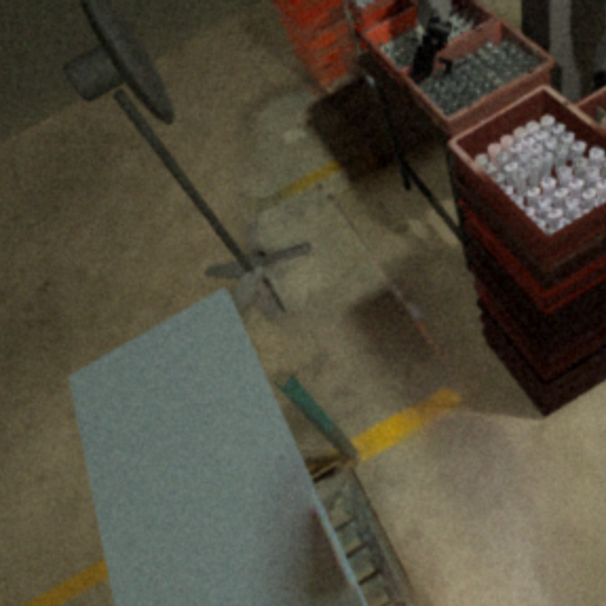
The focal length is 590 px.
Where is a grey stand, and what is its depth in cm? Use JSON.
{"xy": [117, 41], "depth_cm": 180.7}
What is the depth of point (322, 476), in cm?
243.1
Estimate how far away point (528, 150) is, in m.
1.550
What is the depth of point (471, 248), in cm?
196.7
